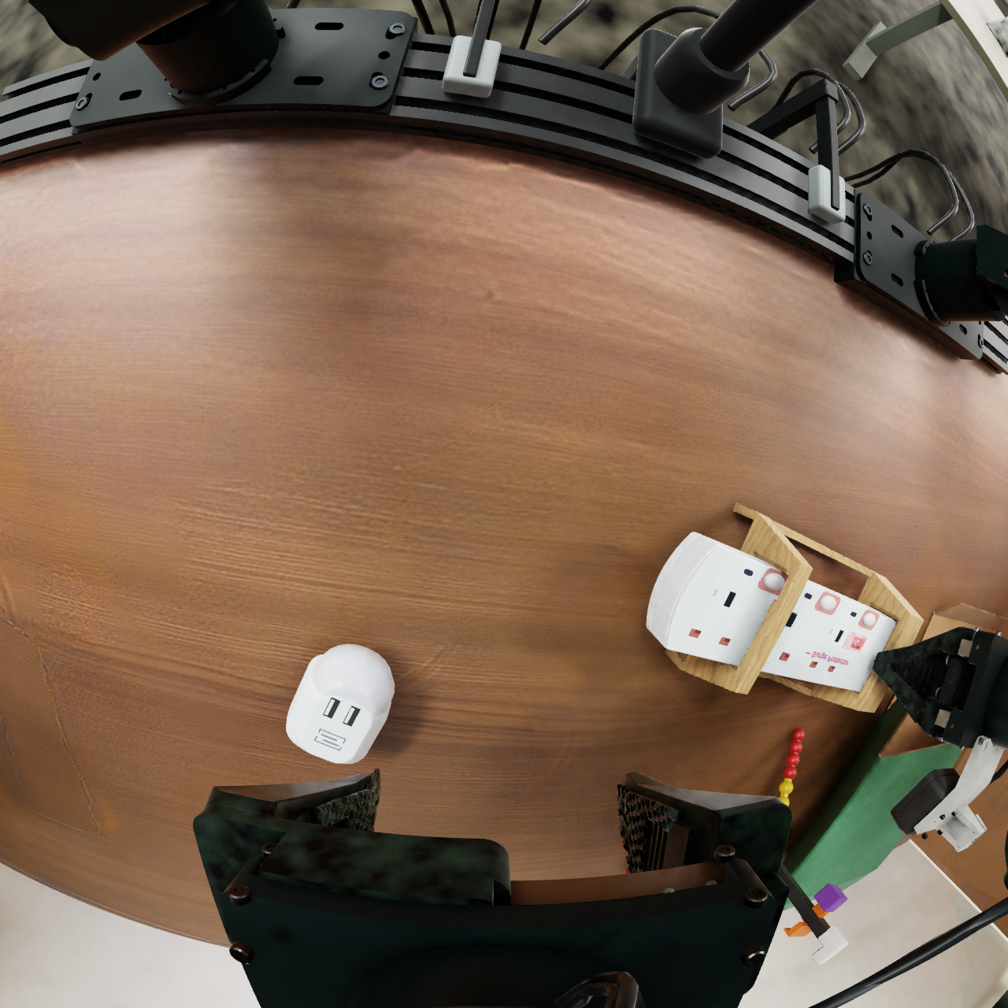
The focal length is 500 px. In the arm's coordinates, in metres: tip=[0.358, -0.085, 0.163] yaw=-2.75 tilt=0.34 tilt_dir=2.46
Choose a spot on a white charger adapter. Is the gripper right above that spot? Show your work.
White charger adapter: pixel (361, 684)
Where the gripper would land: (463, 633)
Error right in the image ≈ -0.056 m
Error up in the image ≈ -0.001 m
Image right, in the arm's axes = (cos(yaw), sin(yaw)) = (cos(-2.75), sin(-2.75)) = (-0.924, -0.382)
Image up, in the arm's axes = (-sin(yaw), cos(yaw)) = (0.382, -0.924)
Move = error right · image right + error up · image up = -0.056 · (-0.924, -0.382) + (-0.001) · (0.382, -0.924) = (0.051, 0.022) m
Goal = tip + move = (0.358, -0.085) + (0.051, 0.022) = (0.409, -0.063) m
Length of the move = √(0.051² + 0.022²) = 0.056 m
Lined up (within 0.02 m)? 0.056 ≥ 0.02, so no
